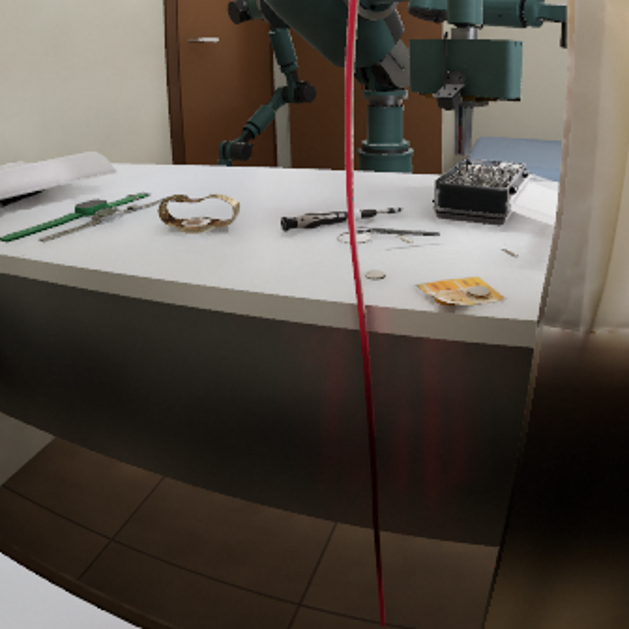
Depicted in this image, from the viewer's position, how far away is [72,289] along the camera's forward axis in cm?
64.6

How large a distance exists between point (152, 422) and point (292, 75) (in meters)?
1.313

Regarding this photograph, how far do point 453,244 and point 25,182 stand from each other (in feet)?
2.181

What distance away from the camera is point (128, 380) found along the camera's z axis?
2.225ft

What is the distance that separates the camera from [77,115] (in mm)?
1427

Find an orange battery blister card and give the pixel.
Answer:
(457,289)

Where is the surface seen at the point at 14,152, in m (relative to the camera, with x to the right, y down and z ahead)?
(-0.791, -0.383, 1.240)

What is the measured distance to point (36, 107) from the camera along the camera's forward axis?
1274 millimetres

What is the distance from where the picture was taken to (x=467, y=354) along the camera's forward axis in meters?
0.493

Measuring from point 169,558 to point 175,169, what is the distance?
810mm

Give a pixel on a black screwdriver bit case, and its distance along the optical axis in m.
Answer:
[487, 197], 0.616 m

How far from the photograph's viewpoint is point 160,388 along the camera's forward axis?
66.0 centimetres

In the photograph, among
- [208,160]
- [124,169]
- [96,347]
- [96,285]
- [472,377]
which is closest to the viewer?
[472,377]

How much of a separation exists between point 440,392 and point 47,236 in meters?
0.515

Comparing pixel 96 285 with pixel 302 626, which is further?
pixel 302 626

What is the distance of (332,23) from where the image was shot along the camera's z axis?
1.150 m

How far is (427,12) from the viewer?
0.900 meters

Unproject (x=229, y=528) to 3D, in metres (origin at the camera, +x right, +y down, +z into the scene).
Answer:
(-0.197, 0.485, 1.174)

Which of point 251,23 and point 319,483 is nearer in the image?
point 319,483
